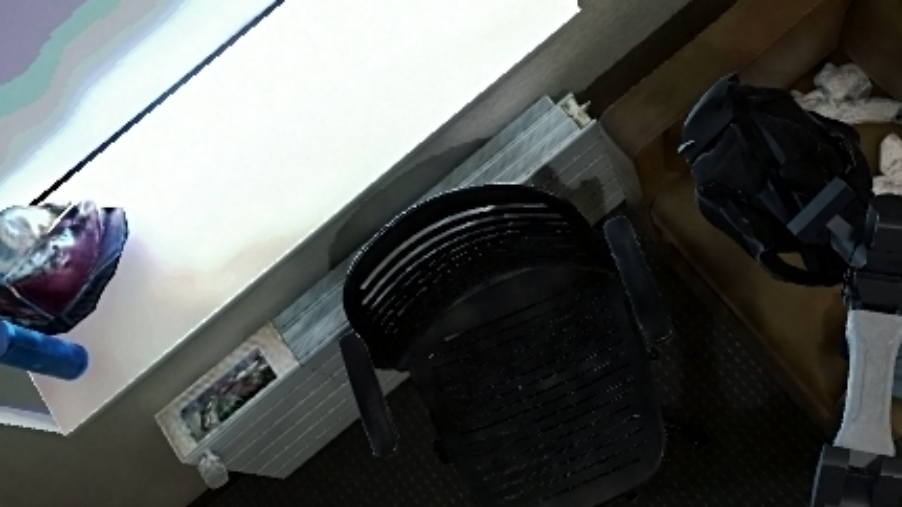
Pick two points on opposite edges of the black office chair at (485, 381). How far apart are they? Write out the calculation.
Physical size ≈ 57.8 cm
Edges: (363, 423), (670, 320)
Apparent size = sqrt((670 - 363)^2 + (423 - 320)^2) = 324 px
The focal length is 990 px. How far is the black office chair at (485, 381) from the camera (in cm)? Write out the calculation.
Distance = focal length * physical size / apparent size = 990 * 57.8 / 324 = 176.6 cm
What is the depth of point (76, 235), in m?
1.822
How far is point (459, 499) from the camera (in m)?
2.427
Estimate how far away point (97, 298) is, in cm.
188.4
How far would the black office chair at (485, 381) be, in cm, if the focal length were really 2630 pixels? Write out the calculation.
Distance = focal length * physical size / apparent size = 2630 * 57.8 / 324 = 469.2 cm
